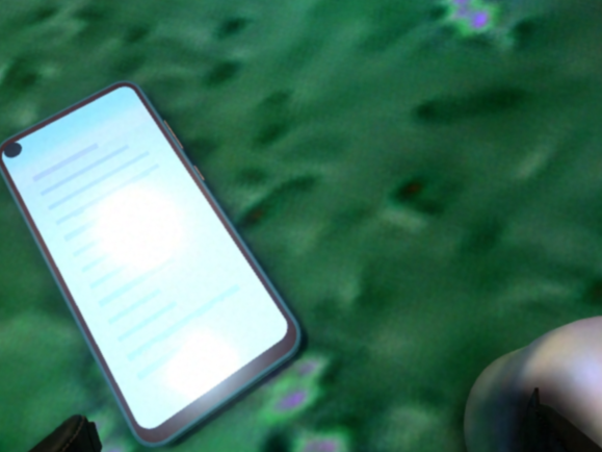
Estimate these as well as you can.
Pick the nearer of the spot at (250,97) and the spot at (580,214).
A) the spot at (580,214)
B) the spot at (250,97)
A) the spot at (580,214)
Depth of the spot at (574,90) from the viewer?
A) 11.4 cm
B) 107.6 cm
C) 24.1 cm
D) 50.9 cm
C) 24.1 cm
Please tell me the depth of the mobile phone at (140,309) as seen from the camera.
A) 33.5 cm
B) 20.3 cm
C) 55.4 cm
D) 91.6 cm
B) 20.3 cm
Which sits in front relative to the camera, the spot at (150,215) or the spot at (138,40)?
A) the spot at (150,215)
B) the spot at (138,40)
A) the spot at (150,215)
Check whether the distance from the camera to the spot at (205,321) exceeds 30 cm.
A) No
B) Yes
A) No
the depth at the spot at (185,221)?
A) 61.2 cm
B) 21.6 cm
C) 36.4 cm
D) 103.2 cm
B) 21.6 cm
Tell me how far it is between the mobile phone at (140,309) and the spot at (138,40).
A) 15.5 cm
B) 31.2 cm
A) 15.5 cm
